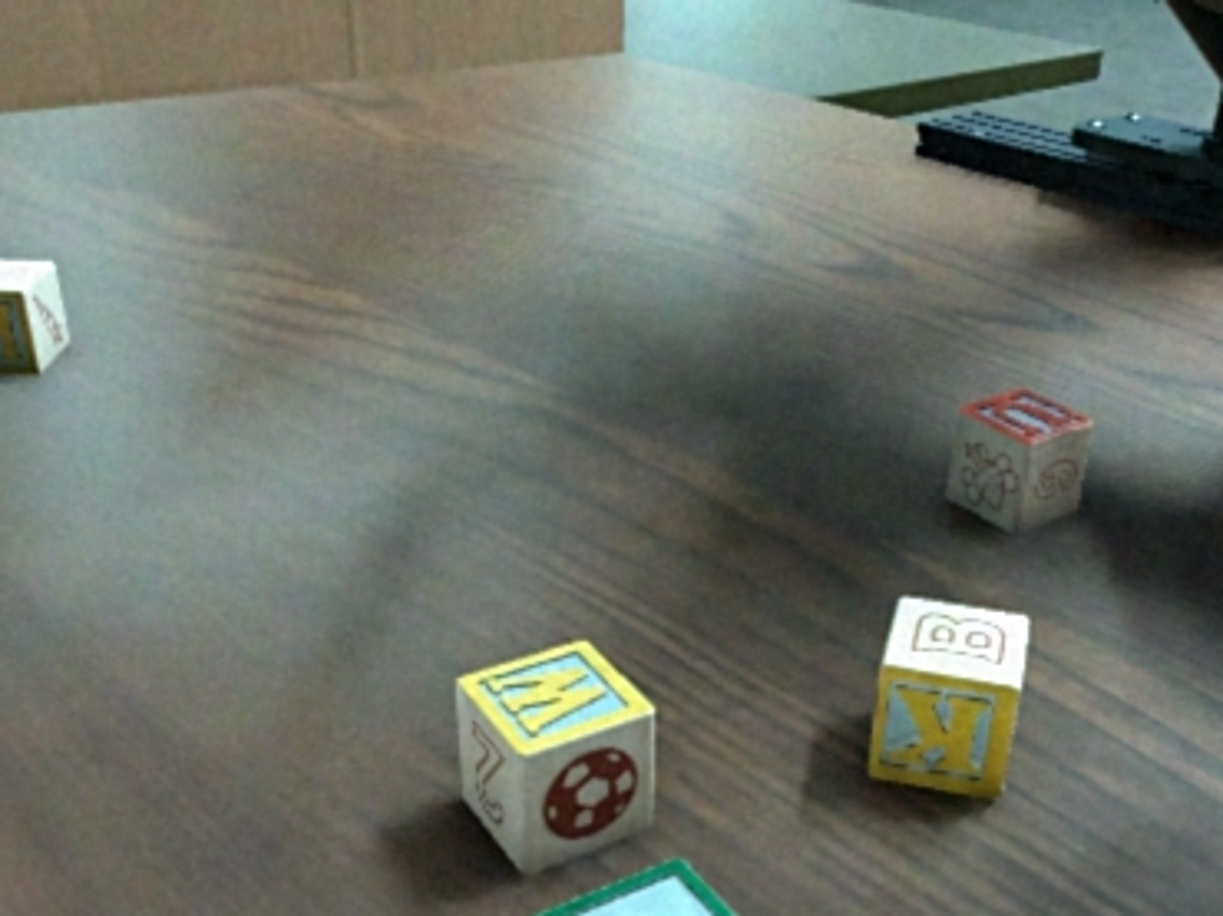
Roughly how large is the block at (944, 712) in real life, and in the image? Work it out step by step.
Actual size: about 4.1 cm
Endpoints: (932, 786), (962, 605)
Apparent size = sqrt((962 - 932)^2 + (786 - 605)^2) = 183 px
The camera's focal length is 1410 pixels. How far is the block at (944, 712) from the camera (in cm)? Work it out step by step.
Distance from the camera = focal length * actual size / apparent size = 1410 * 4.1 / 183 = 31.6 cm
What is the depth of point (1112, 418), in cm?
49.8
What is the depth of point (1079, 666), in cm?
35.4
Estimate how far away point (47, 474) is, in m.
0.409
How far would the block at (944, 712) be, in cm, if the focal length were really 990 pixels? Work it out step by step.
Distance from the camera = focal length * actual size / apparent size = 990 * 4.1 / 183 = 22.2 cm
